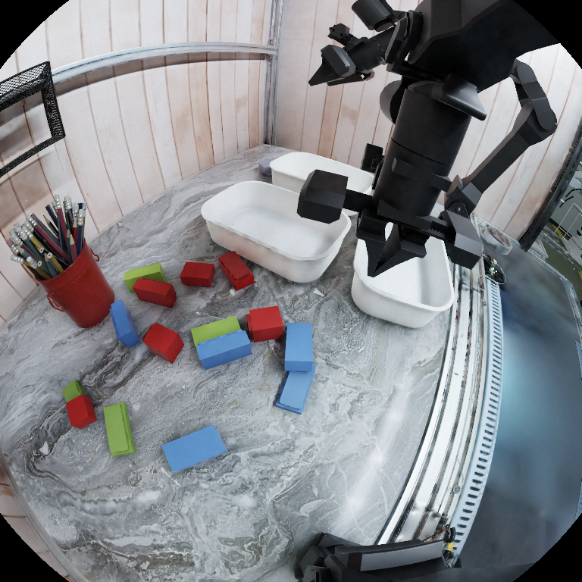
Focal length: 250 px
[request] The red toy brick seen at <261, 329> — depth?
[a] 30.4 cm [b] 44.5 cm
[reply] a
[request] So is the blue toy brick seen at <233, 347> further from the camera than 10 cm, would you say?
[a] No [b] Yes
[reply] b
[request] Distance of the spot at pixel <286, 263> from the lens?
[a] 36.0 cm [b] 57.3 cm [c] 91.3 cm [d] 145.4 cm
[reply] a
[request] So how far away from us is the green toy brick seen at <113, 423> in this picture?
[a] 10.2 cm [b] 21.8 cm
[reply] b
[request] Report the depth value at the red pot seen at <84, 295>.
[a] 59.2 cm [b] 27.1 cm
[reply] b
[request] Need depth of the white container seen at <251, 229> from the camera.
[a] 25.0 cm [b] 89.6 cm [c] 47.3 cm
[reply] c
